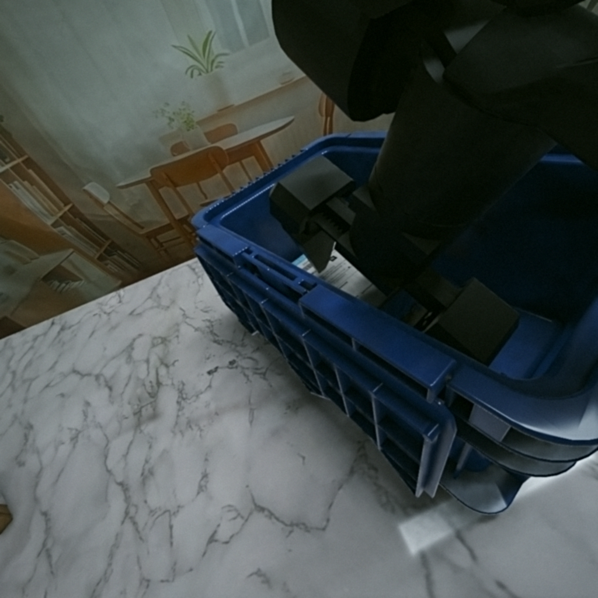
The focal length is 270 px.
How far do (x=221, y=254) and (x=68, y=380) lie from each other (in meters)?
0.347

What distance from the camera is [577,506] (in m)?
0.161

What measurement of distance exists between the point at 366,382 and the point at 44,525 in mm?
338

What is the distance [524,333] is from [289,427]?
0.719 ft

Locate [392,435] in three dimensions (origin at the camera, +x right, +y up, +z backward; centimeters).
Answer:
(4.5, -6.6, -13.0)

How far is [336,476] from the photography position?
0.679 feet

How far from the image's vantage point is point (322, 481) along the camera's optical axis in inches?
8.17

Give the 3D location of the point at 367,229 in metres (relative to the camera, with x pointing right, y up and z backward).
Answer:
(0.037, 0.038, -0.148)

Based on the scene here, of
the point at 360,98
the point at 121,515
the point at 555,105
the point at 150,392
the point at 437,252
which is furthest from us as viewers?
the point at 150,392

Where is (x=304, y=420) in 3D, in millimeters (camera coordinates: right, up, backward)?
(5, -109, -244)

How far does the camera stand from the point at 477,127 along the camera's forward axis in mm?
82

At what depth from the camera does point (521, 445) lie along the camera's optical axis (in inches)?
3.41

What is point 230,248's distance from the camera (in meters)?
0.194

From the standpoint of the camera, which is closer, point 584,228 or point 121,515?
point 584,228

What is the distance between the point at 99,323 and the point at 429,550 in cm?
52.2

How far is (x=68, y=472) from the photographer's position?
0.913 feet

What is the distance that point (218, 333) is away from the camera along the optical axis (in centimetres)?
35.5

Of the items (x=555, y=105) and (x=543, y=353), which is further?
(x=543, y=353)

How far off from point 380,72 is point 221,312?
33.0 centimetres

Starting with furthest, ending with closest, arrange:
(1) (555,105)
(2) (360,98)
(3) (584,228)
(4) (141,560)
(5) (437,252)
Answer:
(4) (141,560) → (3) (584,228) → (5) (437,252) → (2) (360,98) → (1) (555,105)

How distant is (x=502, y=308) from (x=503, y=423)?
114 millimetres

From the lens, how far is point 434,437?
9.9 cm

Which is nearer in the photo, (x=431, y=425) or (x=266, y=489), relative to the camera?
(x=431, y=425)
